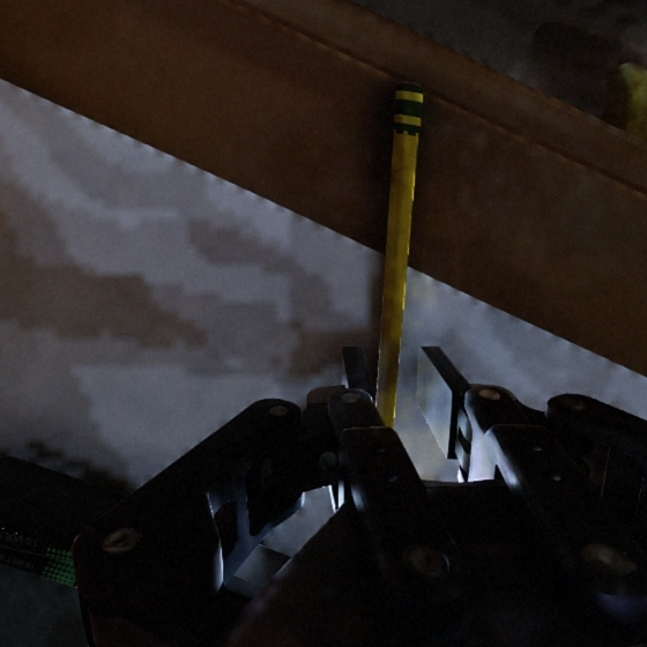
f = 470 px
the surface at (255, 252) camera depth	16.2 centimetres
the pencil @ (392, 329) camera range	16.6 centimetres
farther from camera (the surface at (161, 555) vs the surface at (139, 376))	The surface at (139, 376)
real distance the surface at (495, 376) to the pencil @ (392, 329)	4.6 centimetres
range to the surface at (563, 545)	6.9 centimetres
